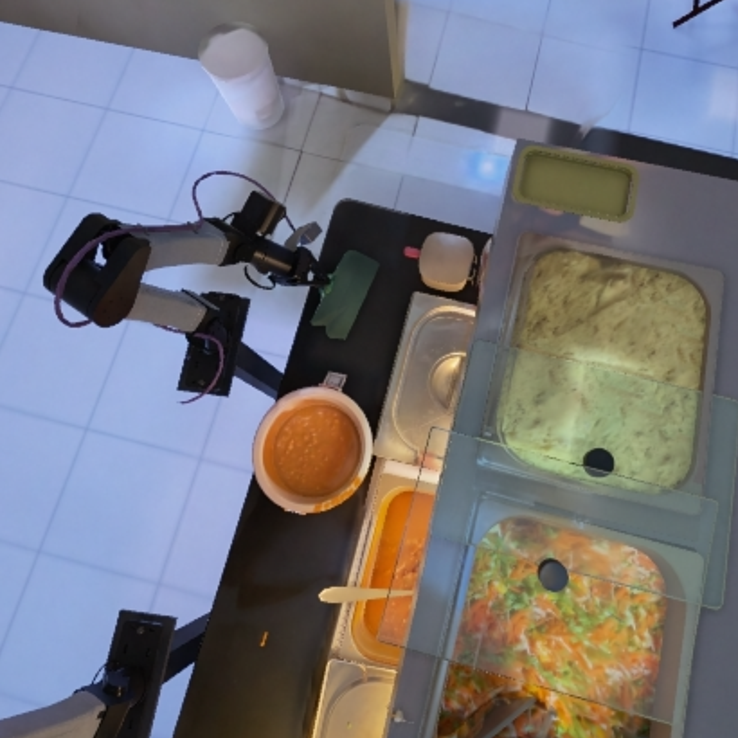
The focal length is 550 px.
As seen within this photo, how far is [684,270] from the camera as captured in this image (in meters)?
0.675

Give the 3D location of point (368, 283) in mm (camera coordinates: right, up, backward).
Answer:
(4, 184, -1158)

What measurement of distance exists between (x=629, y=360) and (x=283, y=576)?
737 mm

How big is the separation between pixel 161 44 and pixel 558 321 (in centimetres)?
230.3

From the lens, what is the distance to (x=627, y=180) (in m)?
0.726

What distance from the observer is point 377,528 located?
3.458 ft

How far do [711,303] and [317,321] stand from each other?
2.344 feet

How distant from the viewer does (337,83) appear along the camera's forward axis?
2197 millimetres

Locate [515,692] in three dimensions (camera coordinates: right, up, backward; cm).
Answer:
(17.6, -37.8, -64.6)

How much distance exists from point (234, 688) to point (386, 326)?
71.3cm

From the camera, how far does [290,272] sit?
105.8 cm

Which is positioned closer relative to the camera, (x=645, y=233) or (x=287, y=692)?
(x=645, y=233)

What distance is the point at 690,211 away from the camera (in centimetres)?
69.6

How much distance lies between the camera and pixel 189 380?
1.126 meters

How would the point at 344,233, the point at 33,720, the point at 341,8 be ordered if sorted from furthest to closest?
the point at 341,8
the point at 344,233
the point at 33,720

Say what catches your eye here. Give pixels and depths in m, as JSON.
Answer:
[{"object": "round food container", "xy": [308, 438], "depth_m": 1.088}, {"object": "green cloth", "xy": [359, 272], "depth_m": 1.162}, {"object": "transparent pane", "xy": [476, 562], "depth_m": 0.622}]

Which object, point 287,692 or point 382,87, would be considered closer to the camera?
point 287,692

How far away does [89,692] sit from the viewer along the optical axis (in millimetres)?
897
